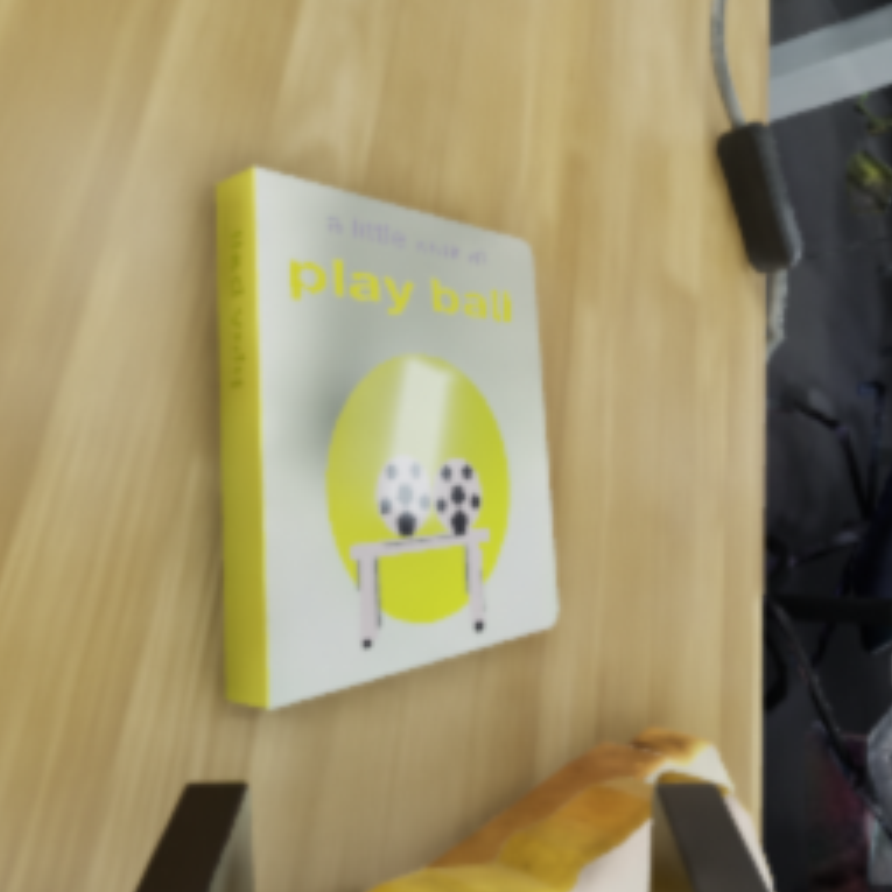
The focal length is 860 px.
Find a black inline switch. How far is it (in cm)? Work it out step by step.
Location: (767, 229)
Edges: (739, 126), (779, 272)
Size in the image = √((779 − 739)² + (272 − 126)²) = 151 px
Physical size ≈ 6.3 cm
Depth = focal length × physical size / size in the image = 860 × 6.3 / 151 = 35.9 cm
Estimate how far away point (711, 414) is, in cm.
32.8
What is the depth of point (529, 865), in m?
0.170
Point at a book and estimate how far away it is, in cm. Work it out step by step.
Location: (407, 505)
Edges: (383, 202), (392, 675)
Size in the image = √((392 − 383)² + (675 − 202)²) = 473 px
Physical size ≈ 9.9 cm
Depth = focal length × physical size / size in the image = 860 × 9.9 / 473 = 18.0 cm
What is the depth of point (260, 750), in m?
0.163
